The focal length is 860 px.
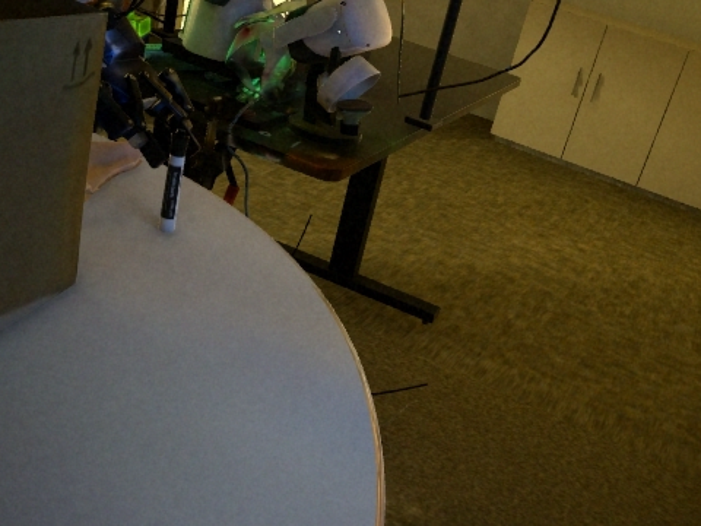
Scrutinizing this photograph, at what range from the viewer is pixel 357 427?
726 millimetres

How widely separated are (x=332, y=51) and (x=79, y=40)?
23.74 inches

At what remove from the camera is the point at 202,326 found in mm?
815

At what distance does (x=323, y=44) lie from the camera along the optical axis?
49.65 inches

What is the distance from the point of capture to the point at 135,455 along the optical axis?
0.635 meters

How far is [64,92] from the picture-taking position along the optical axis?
71.4 centimetres

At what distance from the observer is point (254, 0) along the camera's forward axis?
140.1cm

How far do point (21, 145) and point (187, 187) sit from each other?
16.77 inches

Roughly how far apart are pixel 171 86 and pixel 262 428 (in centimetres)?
47.0

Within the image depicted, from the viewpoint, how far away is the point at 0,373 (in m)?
0.686

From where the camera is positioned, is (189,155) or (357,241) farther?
(357,241)

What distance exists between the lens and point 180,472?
0.628 metres

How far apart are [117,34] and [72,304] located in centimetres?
30.6

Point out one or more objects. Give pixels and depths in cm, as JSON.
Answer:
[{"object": "white rounded shell", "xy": [345, 18], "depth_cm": 123.5}]

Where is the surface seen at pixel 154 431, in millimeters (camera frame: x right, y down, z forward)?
(-151, 129, 663)

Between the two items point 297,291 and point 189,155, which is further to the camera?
point 189,155

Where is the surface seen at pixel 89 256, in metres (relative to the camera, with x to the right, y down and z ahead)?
(-0.267, -0.007, 0.889)

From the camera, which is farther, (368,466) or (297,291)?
(297,291)
